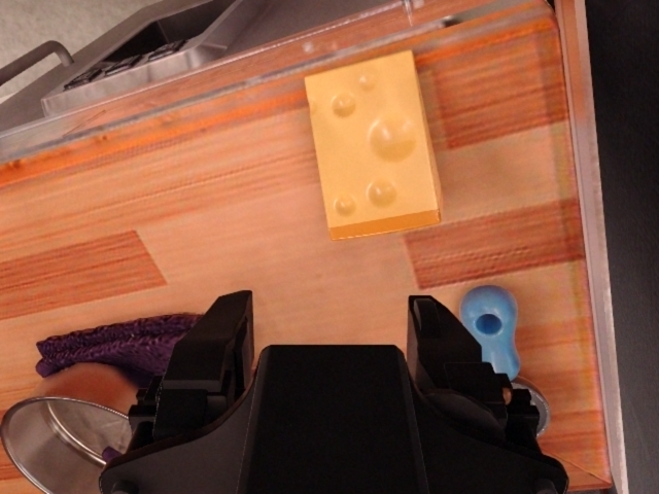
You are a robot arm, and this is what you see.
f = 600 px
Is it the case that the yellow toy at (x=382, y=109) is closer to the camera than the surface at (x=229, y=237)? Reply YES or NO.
YES
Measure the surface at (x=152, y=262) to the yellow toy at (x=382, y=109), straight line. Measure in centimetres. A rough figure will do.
13 centimetres
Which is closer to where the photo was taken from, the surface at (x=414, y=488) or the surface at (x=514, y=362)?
the surface at (x=414, y=488)
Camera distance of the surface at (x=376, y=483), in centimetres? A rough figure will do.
9 centimetres
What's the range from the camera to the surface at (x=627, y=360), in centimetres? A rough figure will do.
60 centimetres
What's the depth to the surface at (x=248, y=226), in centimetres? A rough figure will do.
25 centimetres
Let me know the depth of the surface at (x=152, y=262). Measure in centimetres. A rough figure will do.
27 centimetres
